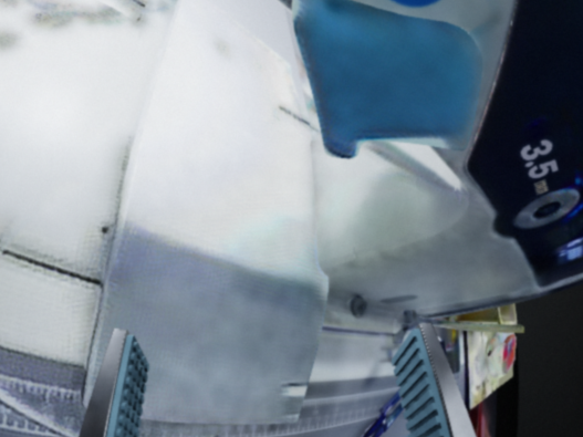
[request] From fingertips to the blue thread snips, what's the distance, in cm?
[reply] 23.8 cm
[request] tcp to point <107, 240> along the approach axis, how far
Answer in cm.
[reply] 5.6 cm
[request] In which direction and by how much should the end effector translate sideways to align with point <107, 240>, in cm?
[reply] 8.1 cm left
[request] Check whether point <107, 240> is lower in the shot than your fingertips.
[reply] no
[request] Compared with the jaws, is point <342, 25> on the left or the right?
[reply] right
